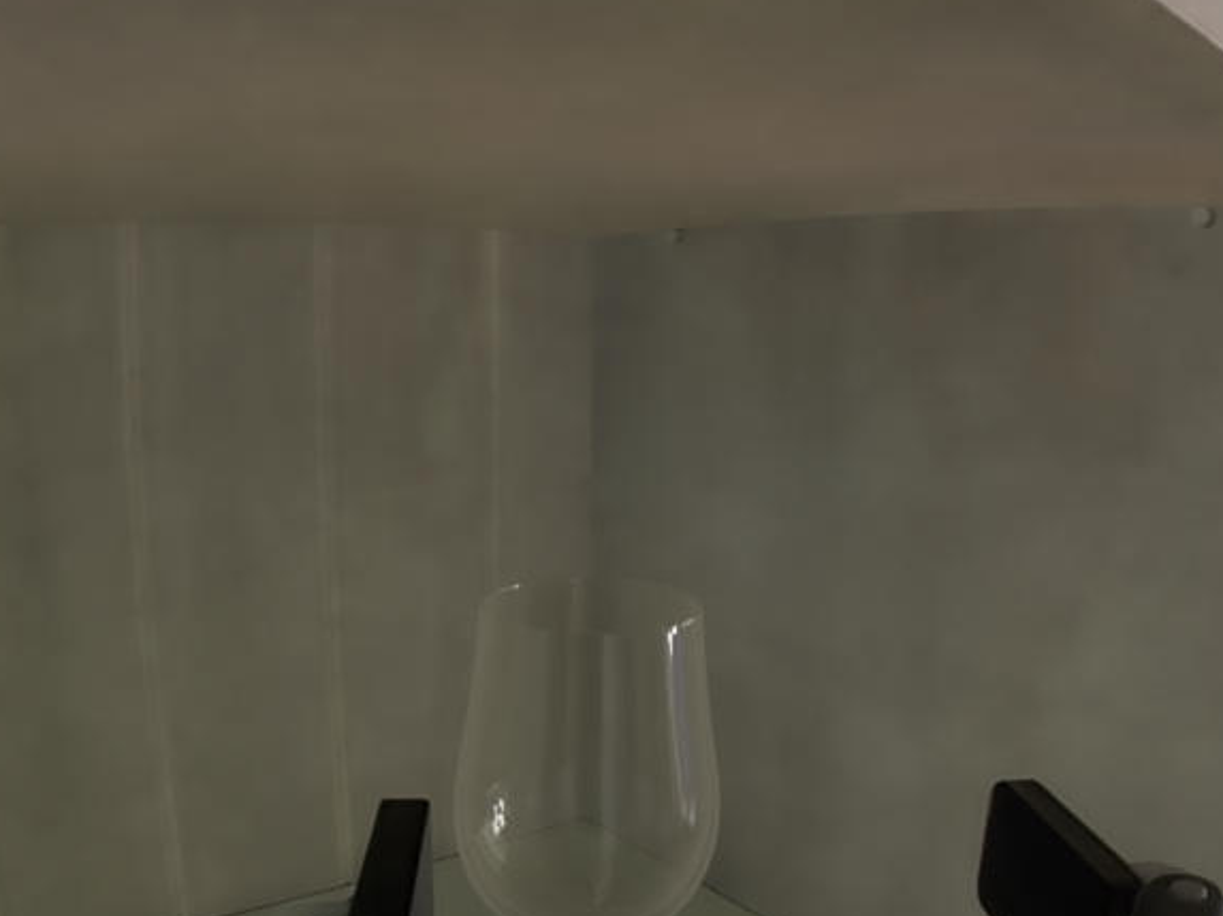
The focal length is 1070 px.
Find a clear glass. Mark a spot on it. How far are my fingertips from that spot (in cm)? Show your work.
Where the fingertips would meet: at (704, 815), depth ≈ 16.6 cm
Clear glass: at (581, 673), depth ≈ 30.8 cm
Forward = object depth - fingertip depth = 30.8 - 16.6 = 14.2 cm
Right of the fingertips ≈ -1.2 cm
Down from the fingertips ≈ -0.7 cm
Distance = sqrt(forward^2 + right^2 + down^2) = sqrt(14.2^2 + (-1.2)^2 + (-0.7)^2) = 14.3 cm
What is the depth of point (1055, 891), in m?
0.129
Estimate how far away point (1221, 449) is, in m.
0.209
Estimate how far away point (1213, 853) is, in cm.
21.7
